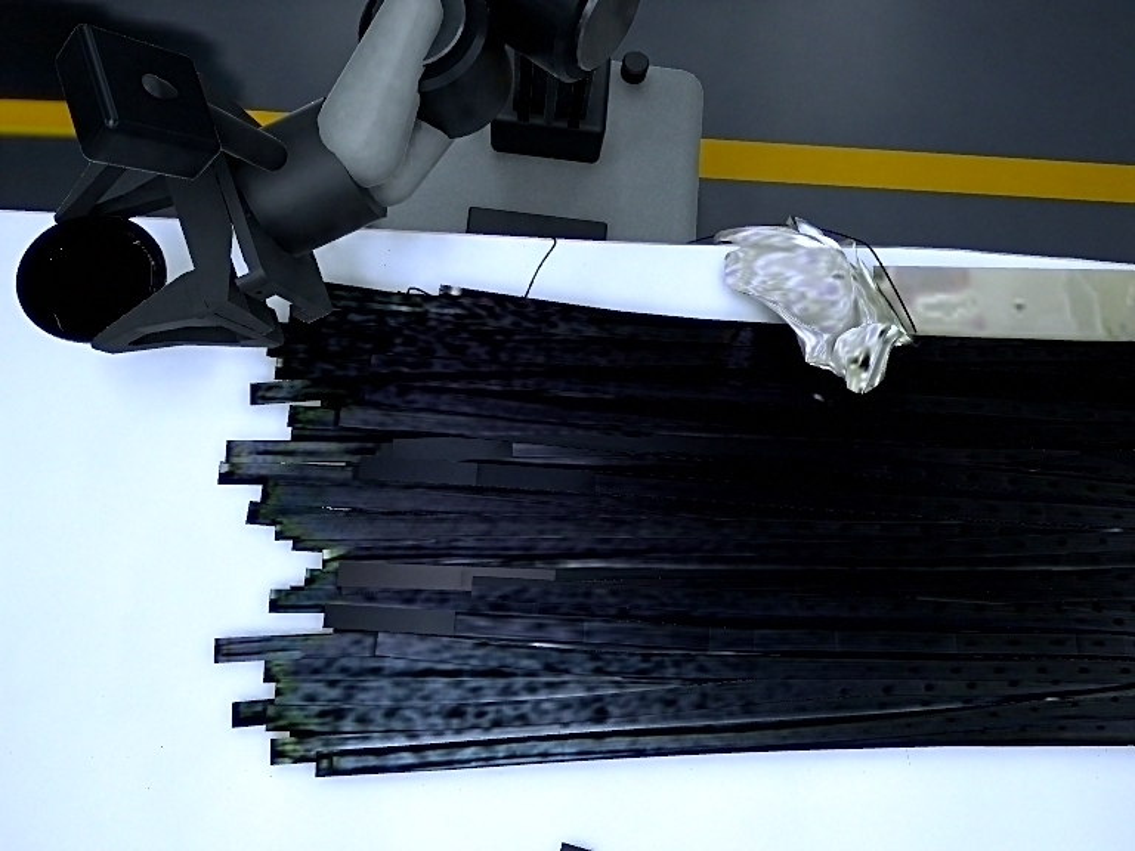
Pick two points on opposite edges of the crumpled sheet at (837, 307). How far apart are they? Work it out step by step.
Actual size ≈ 12.1 cm
Opposite edges: (752, 226), (888, 356)
Size in the image = √((888 - 752)² + (356 - 226)²) = 188 px
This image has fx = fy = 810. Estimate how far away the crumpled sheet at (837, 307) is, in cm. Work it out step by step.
Depth = focal length · actual size / size in the image = 810 · 12.1 / 188 = 52.1 cm
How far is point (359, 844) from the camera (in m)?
0.436
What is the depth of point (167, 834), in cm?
43.0
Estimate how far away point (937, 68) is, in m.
1.500
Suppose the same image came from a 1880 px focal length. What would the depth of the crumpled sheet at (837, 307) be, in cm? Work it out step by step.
Depth = focal length · actual size / size in the image = 1880 · 12.1 / 188 = 121.0 cm
